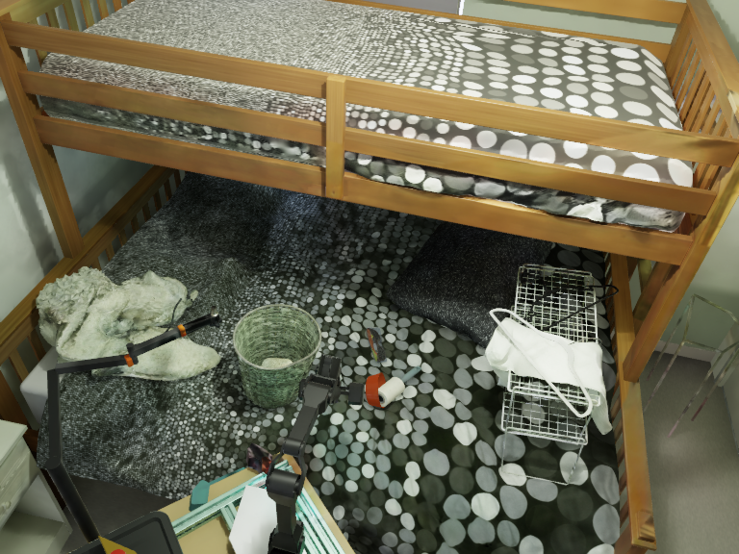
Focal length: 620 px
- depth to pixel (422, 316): 7.9 ft.
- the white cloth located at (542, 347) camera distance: 6.0 ft.
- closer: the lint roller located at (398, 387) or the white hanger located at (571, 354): The white hanger.
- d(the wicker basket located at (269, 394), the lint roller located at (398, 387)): 1.4 ft.
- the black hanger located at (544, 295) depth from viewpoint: 6.7 ft.
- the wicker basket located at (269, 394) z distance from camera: 6.6 ft.
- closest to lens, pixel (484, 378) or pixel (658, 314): Pixel (658, 314).
